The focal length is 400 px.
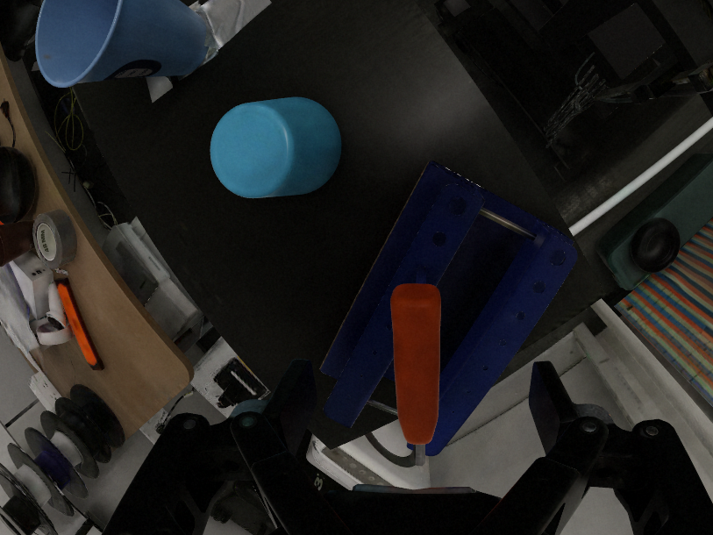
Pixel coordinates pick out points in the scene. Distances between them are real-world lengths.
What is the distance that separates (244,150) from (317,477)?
52.80 inches

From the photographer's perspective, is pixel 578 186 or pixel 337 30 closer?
pixel 337 30

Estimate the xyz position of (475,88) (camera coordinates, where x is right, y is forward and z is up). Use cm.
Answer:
(8.5, 26.1, 13.2)

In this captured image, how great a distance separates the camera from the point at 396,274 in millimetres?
233

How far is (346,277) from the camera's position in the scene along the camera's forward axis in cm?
33.0

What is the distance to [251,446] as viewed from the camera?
103 mm

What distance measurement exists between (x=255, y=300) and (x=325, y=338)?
0.071m

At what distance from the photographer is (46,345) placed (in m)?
0.781

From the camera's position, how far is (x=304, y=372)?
0.146 metres

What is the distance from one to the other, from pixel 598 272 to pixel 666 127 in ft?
1.925

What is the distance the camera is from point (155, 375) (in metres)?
0.761

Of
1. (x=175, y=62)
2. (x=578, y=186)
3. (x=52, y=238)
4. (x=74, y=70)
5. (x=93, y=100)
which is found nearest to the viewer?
(x=74, y=70)

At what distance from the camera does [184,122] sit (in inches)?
12.31

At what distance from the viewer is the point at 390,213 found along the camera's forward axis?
0.305 m

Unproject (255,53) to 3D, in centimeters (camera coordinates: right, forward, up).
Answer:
(-8.9, 28.2, 16.8)

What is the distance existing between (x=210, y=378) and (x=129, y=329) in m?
0.505

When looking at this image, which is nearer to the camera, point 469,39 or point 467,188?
point 467,188

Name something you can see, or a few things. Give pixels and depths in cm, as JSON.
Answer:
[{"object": "blue cup", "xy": [125, 21], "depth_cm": 17.3}, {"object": "green box", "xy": [681, 206], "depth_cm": 93.1}]
